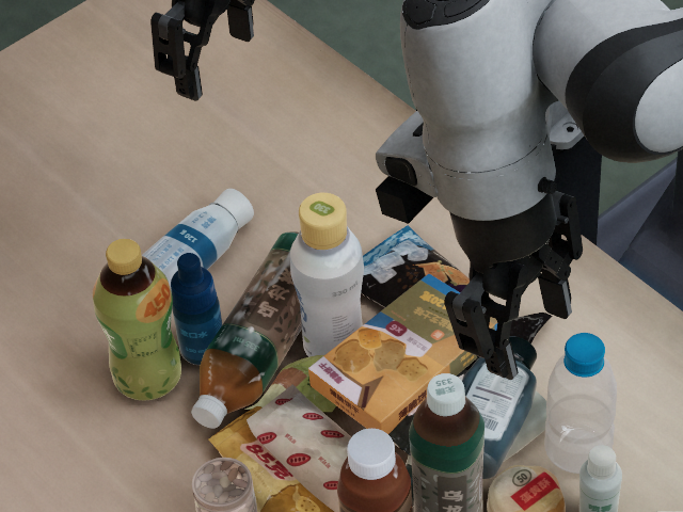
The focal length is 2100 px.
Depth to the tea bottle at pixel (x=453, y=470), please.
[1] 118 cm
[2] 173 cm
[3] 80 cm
2

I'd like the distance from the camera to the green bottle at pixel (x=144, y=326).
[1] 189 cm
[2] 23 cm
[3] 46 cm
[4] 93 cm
1

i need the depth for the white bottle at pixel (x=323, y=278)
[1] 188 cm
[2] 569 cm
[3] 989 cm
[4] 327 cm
1

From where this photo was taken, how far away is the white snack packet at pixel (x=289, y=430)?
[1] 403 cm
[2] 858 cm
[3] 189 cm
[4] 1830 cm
3

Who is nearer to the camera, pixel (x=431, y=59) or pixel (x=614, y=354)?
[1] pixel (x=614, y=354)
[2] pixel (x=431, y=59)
2

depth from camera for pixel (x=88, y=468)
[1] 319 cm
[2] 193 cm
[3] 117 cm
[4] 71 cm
2

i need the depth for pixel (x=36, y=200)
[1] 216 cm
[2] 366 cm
1

